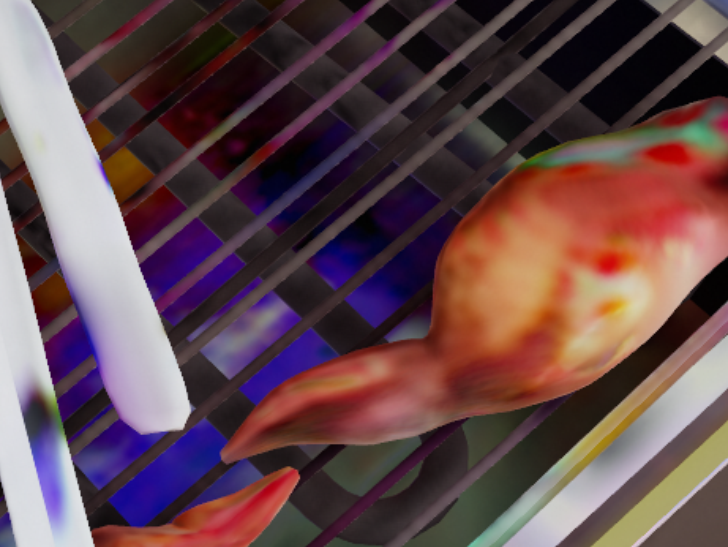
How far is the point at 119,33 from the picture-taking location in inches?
24.79

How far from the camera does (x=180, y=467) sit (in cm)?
75.4

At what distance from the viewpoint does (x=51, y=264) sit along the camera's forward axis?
59.5 cm

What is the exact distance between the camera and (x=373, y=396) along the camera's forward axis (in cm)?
53.9

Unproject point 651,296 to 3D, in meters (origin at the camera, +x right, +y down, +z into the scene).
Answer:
(0.071, 0.006, 0.524)

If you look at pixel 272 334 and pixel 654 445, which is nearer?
pixel 654 445

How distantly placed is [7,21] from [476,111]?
16.0 cm

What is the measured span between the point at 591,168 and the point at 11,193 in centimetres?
18.8

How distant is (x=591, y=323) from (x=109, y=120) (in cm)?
18.7

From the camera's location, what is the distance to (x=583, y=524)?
20.25 inches

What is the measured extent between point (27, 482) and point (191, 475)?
0.892 ft

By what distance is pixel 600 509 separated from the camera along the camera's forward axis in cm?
51.5

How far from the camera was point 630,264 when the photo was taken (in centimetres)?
52.2

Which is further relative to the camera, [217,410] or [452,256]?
[217,410]

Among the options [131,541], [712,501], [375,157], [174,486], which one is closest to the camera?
[131,541]

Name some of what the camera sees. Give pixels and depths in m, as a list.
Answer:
- plump tapered food (671, 196): 0.527 m

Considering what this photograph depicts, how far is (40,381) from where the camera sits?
493mm

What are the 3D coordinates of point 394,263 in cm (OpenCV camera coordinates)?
(1.1, -0.4, 77.9)
